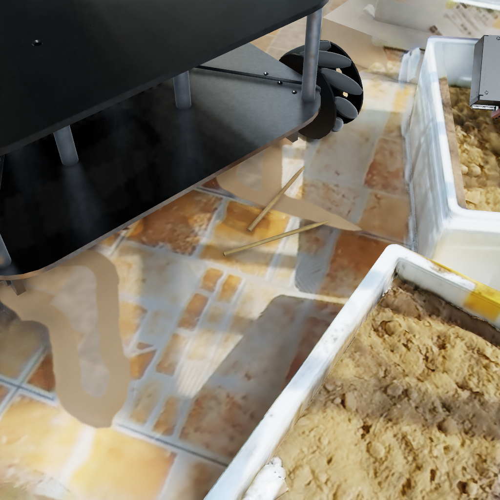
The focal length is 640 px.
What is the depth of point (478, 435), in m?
0.64
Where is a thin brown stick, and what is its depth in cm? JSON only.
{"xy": [250, 245], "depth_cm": 92.0}
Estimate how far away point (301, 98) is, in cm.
93.2
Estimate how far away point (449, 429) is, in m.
0.64
